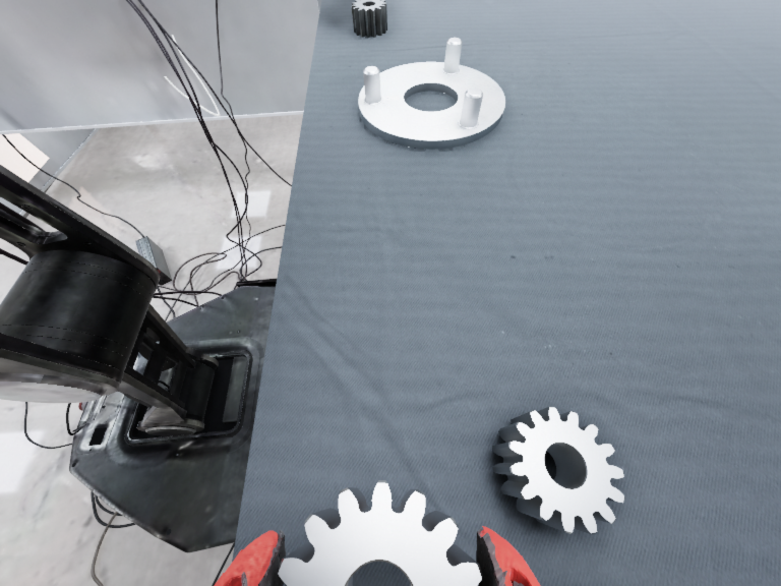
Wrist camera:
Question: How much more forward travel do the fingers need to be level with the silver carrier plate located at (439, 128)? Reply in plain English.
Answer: The forward offset of the silver carrier plate located at (439, 128) from the gripper's fingertips along the gripper's pointing direction is 0.208 meters.

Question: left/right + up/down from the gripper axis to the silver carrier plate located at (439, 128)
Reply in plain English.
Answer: To line the gripper up with the silver carrier plate located at (439, 128) in its own frame, it should move 0.045 meters to the right and 0.172 meters up.

